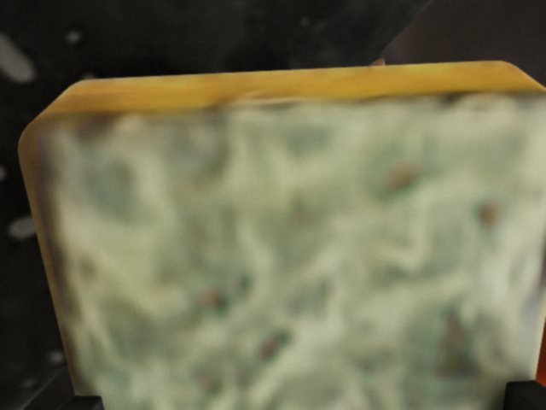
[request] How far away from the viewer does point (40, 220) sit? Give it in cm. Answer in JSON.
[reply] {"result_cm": 8.6}
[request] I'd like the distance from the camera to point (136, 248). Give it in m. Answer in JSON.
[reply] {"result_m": 0.087}
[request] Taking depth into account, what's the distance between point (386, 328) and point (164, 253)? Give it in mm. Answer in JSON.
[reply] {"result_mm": 34}
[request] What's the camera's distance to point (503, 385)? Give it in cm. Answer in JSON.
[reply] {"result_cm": 9.7}
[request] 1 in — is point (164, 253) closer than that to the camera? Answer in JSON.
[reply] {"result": false}
